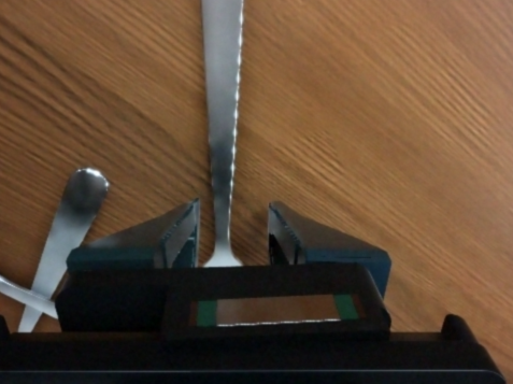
Tell me which way, left or right, the TCP should go for the point at (x=384, y=153). Right
side-to-side offset of the point at (x=501, y=133) from fingertips
(Unit: centimetres) Right: 12.2 cm
gripper pushed 4 cm where it points... still short of the point at (x=384, y=153)? No
Sideways and up-down adjustment to point the claw at the point at (x=182, y=182) in centimetres? Left: 2.4 cm, then up: 0.6 cm
Up or down relative to the camera picture to get the arm pointing at the point at (x=501, y=133)? Up
